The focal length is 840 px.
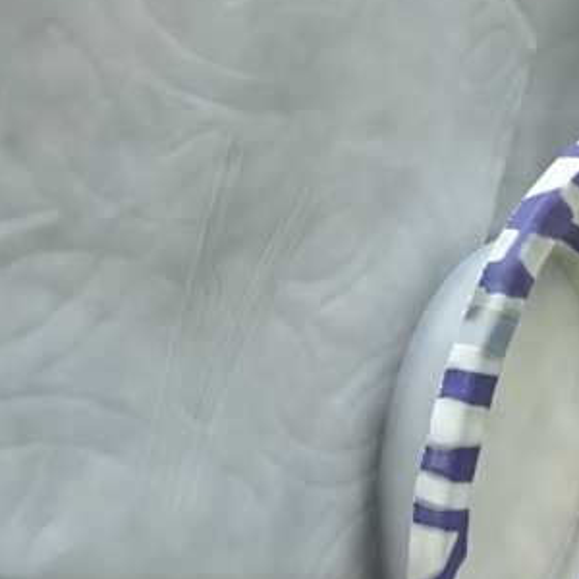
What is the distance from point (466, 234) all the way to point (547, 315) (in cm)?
4.3

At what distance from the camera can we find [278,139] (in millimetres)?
139

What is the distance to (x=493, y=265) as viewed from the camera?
0.132 m

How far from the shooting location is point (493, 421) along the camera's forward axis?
19.4cm

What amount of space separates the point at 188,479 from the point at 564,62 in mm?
143

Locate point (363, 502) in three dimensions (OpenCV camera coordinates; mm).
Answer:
(15, 41, 166)

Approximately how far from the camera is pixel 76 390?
121mm

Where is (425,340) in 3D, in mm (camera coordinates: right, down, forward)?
(27, 10, 163)

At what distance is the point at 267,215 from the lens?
0.460 ft

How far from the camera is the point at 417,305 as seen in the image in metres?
0.171

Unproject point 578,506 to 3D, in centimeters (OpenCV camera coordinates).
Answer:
(8.1, 6.1, 23.0)

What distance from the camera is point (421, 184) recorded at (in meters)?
0.165

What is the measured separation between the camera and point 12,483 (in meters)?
0.114

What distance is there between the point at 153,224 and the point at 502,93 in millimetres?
94

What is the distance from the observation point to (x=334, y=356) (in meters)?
0.157

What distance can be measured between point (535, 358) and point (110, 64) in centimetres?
13.1
